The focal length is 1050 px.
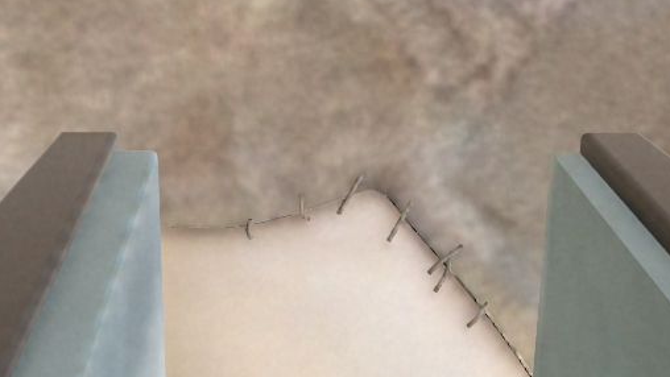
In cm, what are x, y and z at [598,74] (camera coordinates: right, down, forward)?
(6.2, -2.7, 25.1)

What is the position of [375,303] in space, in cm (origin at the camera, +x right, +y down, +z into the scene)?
(0.9, 2.5, 23.5)

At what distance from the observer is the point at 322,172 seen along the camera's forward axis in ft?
0.768

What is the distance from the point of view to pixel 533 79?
0.248m

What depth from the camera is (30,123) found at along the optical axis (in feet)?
0.725

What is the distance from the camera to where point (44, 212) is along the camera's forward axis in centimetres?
6.0

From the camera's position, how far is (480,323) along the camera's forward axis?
0.238 m

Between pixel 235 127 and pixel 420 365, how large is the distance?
2.59 inches

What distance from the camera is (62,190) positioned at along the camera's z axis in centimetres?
6.3

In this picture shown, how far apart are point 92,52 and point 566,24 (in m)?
0.112

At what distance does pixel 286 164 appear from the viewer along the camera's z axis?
0.760 ft

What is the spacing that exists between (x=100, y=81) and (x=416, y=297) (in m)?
0.084

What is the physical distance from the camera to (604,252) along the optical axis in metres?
0.064

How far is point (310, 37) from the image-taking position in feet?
0.786

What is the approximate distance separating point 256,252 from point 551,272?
6.31 inches

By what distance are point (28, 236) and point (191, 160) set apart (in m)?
0.171

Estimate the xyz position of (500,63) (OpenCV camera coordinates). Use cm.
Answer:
(3.9, -2.9, 24.8)
